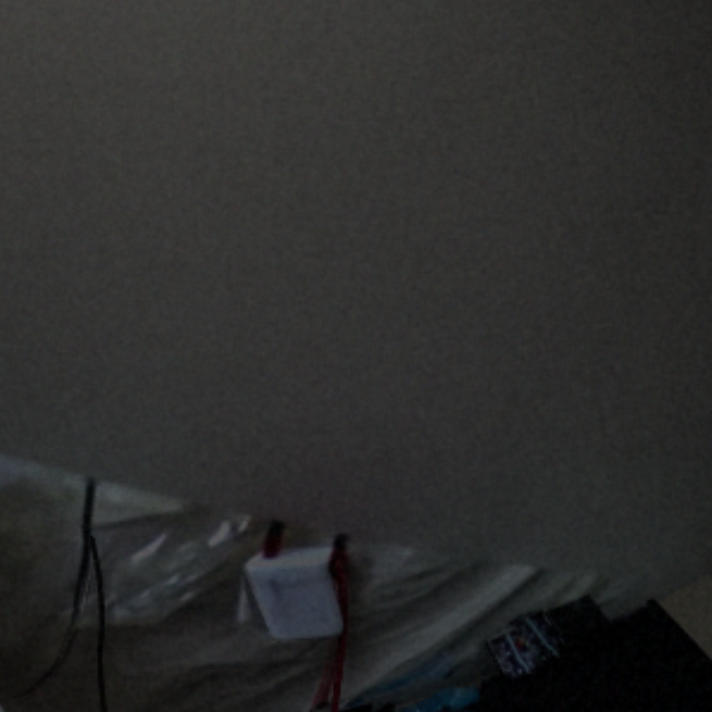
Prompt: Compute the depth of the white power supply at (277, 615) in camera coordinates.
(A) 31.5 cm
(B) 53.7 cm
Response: A

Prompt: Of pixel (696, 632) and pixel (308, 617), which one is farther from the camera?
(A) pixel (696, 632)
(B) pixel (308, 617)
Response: A

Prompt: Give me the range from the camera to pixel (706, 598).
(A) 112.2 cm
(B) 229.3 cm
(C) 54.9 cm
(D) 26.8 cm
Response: C

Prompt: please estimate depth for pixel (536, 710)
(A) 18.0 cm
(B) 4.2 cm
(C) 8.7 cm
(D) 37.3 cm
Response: D

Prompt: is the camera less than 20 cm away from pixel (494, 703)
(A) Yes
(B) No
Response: B

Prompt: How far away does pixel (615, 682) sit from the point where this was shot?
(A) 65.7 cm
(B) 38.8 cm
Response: B

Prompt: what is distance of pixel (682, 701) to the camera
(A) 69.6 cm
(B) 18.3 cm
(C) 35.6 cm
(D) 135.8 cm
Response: C

